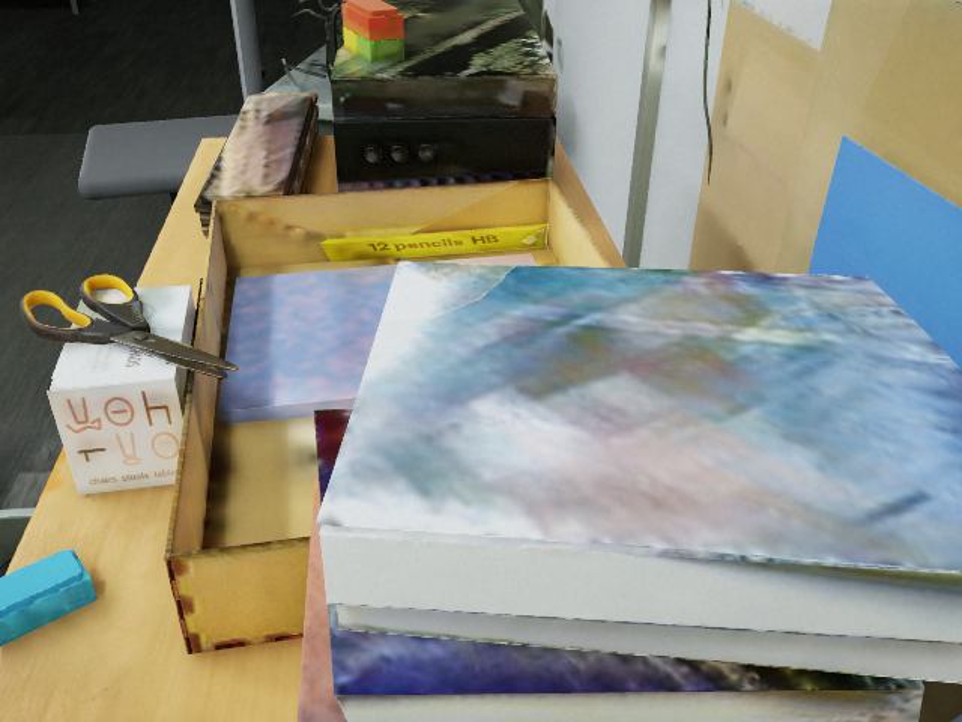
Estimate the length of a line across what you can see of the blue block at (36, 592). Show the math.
Actual size ≈ 3.7 cm
Opposite edges: (24, 567), (50, 622)
Size in the image = √((50 - 24)² + (622 - 567)²) = 61 px
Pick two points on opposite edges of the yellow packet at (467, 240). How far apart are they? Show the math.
Actual size ≈ 23.4 cm
Opposite edges: (324, 251), (545, 235)
Size in the image = √((545 - 324)² + (251 - 235)²) = 222 px
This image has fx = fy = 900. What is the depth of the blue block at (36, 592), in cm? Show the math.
Depth = focal length × actual size / size in the image = 900 × 3.7 / 61 = 54.6 cm
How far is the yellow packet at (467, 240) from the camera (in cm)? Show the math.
Depth = focal length × actual size / size in the image = 900 × 23.4 / 222 = 94.9 cm
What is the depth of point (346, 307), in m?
0.83
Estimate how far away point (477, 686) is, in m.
0.29
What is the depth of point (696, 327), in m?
0.36
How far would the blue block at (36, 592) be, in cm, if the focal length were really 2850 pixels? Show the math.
Depth = focal length × actual size / size in the image = 2850 × 3.7 / 61 = 172.9 cm
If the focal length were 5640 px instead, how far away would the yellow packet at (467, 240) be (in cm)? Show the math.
Depth = focal length × actual size / size in the image = 5640 × 23.4 / 222 = 594.5 cm
